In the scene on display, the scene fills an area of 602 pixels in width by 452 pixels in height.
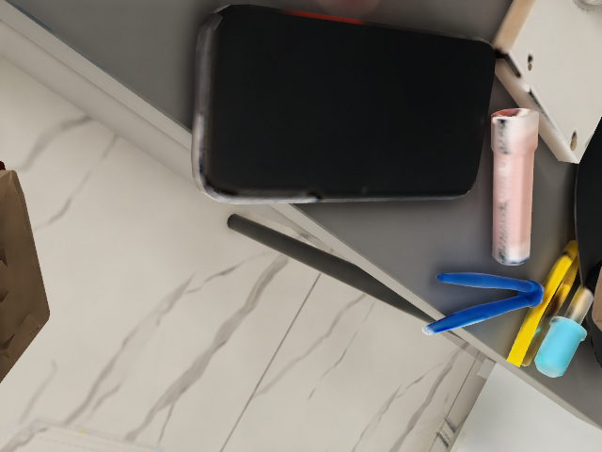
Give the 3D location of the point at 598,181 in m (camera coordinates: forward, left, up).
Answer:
(0.386, -0.210, 0.032)

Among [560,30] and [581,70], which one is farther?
[581,70]

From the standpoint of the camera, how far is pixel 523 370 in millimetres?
397

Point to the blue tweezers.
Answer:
[529, 287]

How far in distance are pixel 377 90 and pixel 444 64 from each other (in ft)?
0.15

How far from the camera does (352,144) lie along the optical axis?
238 millimetres

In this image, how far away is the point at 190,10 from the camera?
0.630 ft

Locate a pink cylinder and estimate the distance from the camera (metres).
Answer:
(514, 222), 0.311 metres

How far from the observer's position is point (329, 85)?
223 mm

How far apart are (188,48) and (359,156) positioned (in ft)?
0.29

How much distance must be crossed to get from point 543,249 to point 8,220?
0.37 meters

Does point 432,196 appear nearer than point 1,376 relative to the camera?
No

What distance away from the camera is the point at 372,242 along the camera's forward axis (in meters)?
0.27

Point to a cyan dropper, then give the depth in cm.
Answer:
[551, 353], 36.3 cm

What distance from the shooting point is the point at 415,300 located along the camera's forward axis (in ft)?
1.10

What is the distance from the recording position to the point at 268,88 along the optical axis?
8.15 inches

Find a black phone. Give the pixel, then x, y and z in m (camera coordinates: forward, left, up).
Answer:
(372, 91), at (0.238, -0.031, 0.058)

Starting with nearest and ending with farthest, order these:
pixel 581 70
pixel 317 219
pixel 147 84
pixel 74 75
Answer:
pixel 147 84, pixel 317 219, pixel 581 70, pixel 74 75

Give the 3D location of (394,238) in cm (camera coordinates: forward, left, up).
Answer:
(28.2, -4.8, -0.7)

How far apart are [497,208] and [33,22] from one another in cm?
25.0

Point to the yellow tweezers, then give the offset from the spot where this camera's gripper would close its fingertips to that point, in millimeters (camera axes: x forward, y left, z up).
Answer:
(532,336), offset (316, -162, -76)

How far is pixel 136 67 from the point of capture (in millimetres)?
186
